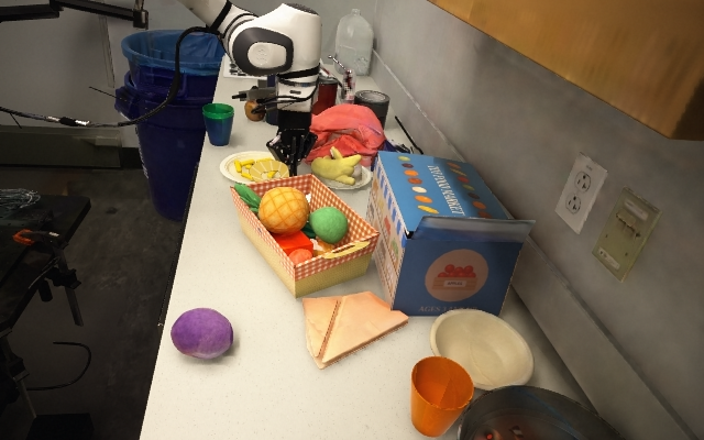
### Estimate depth: the pineapple plush toy at column 278, row 218. (in centimeters) Digits only.
79

### Estimate depth: the peach cloth at column 369, row 314. (in centimeters) Digits only.
75

### Estimate depth: the spot at pixel column 366, row 275. (in centimeters) Digits only.
86

### Estimate depth: the spot at pixel column 63, row 427. (in centimeters) Digits only.
130

### Estimate depth: the yellow plush banana at column 345, row 166. (in centimeters) Digits only.
112

### Estimate depth: the plastic water jug at column 354, row 28. (in centimeters) Digits only.
184

### Looking at this photo, is the spot at pixel column 476, row 418 or the blue toy food box at column 453, row 262 farther from where the picture was taken?
blue toy food box at column 453, row 262

